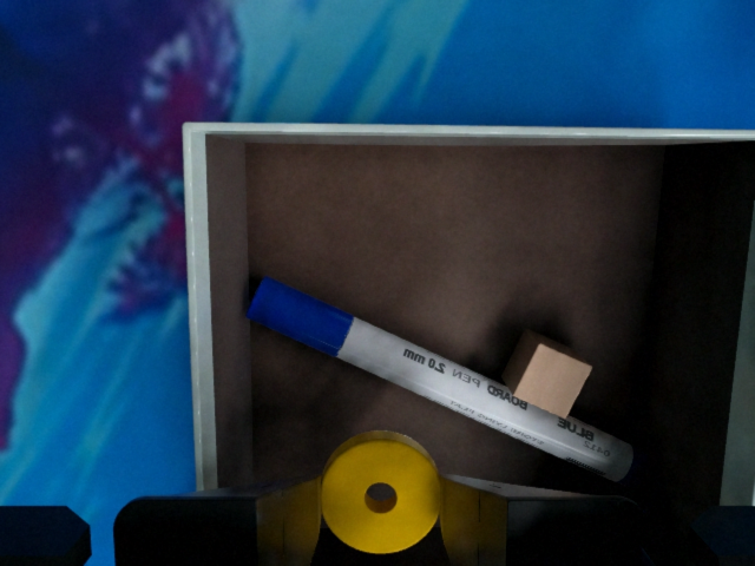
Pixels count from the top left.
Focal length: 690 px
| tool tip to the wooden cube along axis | 1.8 centimetres |
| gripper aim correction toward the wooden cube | right: 5.6 centimetres; up: 2.6 centimetres |
